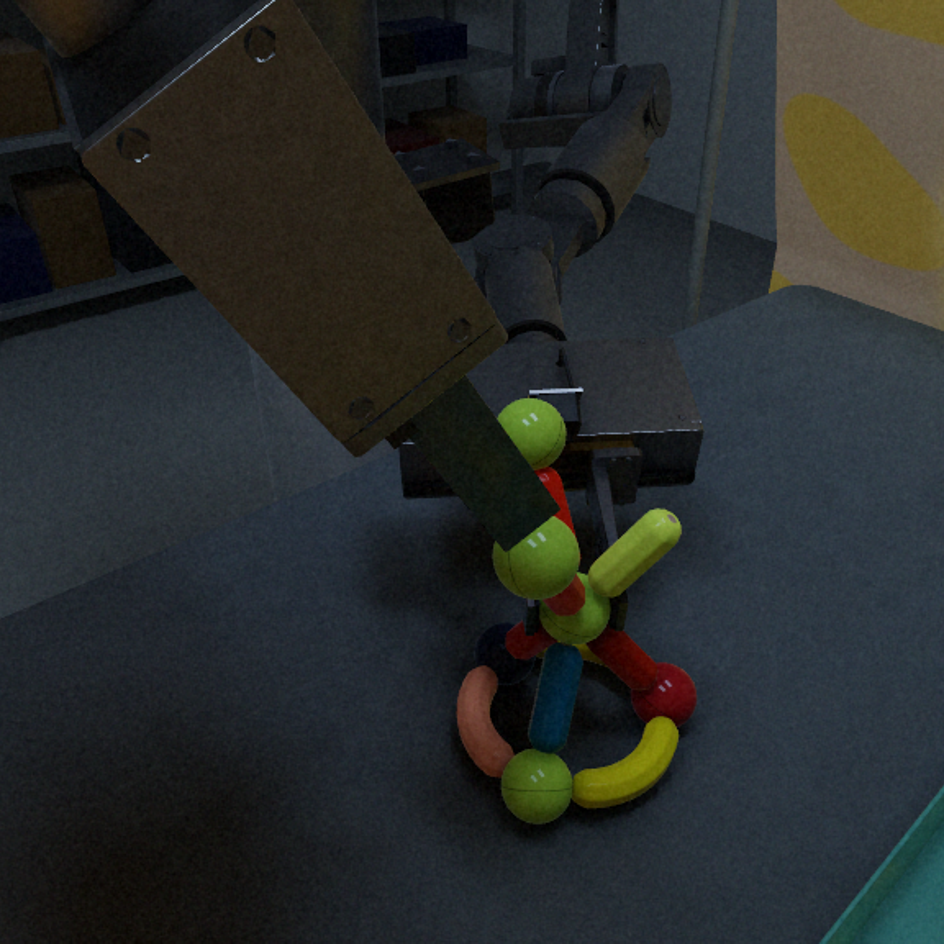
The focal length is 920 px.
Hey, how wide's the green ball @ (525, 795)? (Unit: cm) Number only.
3.3
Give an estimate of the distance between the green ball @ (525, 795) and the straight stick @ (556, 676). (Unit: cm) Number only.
5.6
